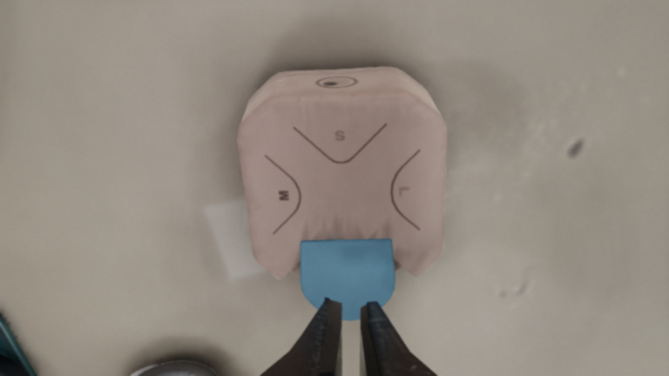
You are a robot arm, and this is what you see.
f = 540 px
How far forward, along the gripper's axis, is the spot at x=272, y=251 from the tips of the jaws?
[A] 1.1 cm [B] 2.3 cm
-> B
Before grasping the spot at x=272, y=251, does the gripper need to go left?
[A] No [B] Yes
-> B
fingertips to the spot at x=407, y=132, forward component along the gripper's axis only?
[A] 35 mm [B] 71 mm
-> A
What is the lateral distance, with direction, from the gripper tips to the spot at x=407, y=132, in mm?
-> right: 15 mm
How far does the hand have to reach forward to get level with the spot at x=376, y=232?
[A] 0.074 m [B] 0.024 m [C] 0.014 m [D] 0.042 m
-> B
